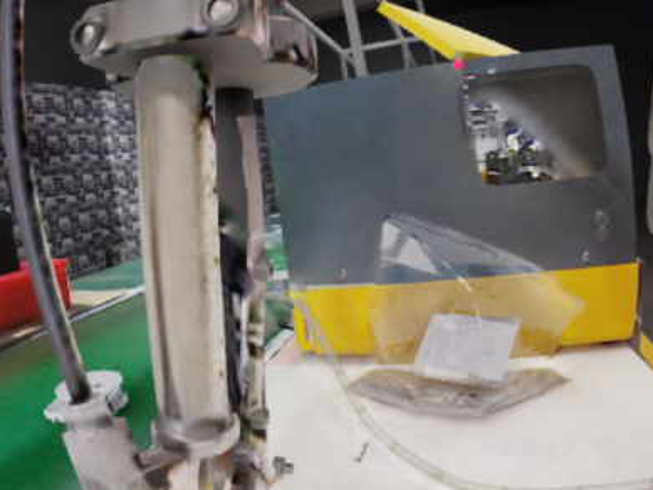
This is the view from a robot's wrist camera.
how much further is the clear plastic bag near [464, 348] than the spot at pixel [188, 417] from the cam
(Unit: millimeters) 255
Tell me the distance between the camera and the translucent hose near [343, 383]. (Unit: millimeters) 339
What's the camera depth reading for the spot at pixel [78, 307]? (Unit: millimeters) 774
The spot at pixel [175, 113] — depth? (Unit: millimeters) 65
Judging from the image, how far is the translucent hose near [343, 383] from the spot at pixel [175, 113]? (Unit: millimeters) 302
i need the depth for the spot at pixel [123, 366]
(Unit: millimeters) 494
